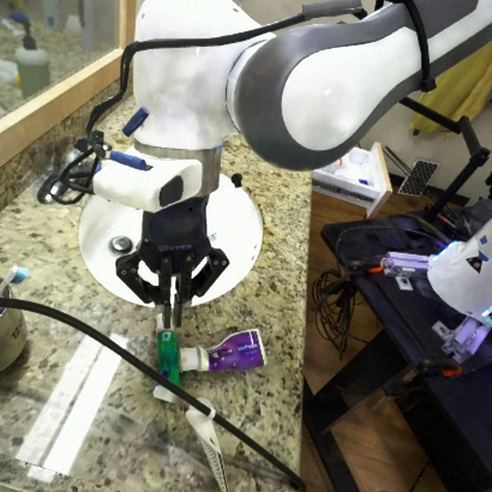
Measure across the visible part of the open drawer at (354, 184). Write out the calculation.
Real span ≈ 20.6 cm
Endpoints: (322, 193), (388, 176)
Span in pixels = √((388 − 322)² + (193 − 176)²) = 68 px
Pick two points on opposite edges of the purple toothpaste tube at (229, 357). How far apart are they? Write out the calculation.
Real span ≈ 4.5 cm
Endpoints: (225, 338), (233, 370)
Span in pixels = √((233 − 225)² + (370 − 338)²) = 33 px
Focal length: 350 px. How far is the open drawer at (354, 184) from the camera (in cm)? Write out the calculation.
Distance from the camera = focal length × real span / span in pixels = 350 × 20.6 / 68 = 106.0 cm
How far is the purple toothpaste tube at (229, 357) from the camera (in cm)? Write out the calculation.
Distance from the camera = focal length × real span / span in pixels = 350 × 4.5 / 33 = 47.7 cm
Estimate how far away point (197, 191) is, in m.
0.32
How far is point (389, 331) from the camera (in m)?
0.75
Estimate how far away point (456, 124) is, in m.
1.13
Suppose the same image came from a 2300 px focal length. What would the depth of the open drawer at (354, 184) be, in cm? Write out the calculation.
Distance from the camera = focal length × real span / span in pixels = 2300 × 20.6 / 68 = 696.8 cm
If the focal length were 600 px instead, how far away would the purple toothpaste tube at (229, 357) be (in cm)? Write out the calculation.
Distance from the camera = focal length × real span / span in pixels = 600 × 4.5 / 33 = 81.8 cm
